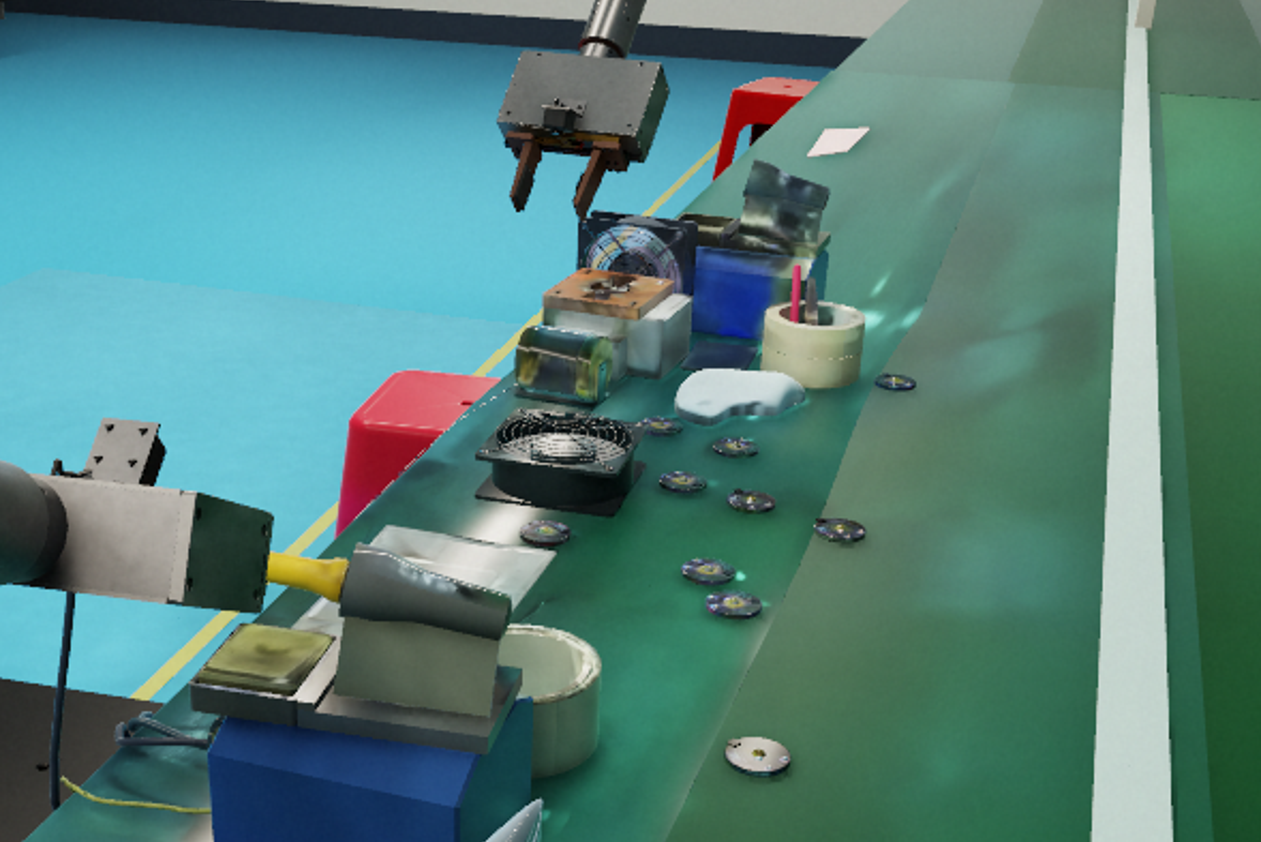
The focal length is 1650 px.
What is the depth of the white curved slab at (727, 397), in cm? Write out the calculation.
Actual size ≈ 12.7 cm
Endpoints: (677, 397), (804, 397)
Apparent size = 804 - 677 = 127 px
Distance = focal length * actual size / apparent size = 1650 * 12.7 / 127 = 165.0 cm
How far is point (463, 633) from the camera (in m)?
0.872
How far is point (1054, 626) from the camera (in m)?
1.178
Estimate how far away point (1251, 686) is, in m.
1.106
